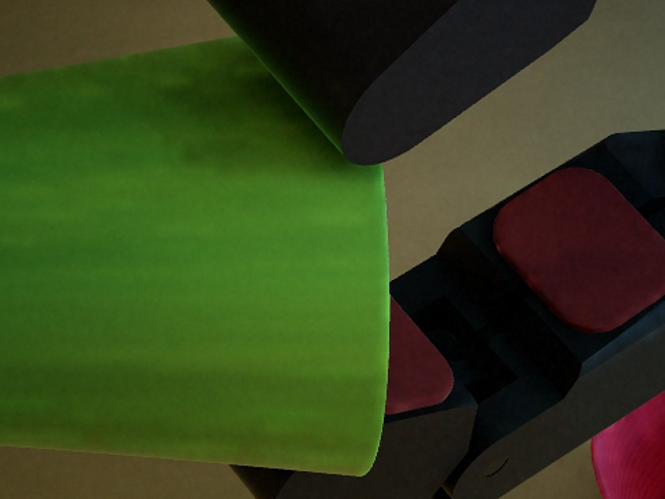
Query: I'd like to know which is nearer the camera: the surface at (518, 167) or the surface at (384, 50).
Result: The surface at (384, 50)
Query: How far away does the surface at (477, 218) sit from the point where this was shot?
Result: 537 millimeters
Query: Measure how far the surface at (13, 419) and the surface at (417, 130) are from each other.
Result: 79 millimeters
Query: Not the pixel distance, the real one: how far is the surface at (578, 226) from the surface at (570, 79)?
Result: 355 millimeters
Query: how far away is the surface at (417, 130) from the camera in this shot
Result: 412 millimeters
Query: Roughly how far is the surface at (384, 50) from the surface at (518, 167) in the actual scene?
Result: 479 millimeters
Query: distance camera the surface at (13, 419)
Result: 427 millimeters
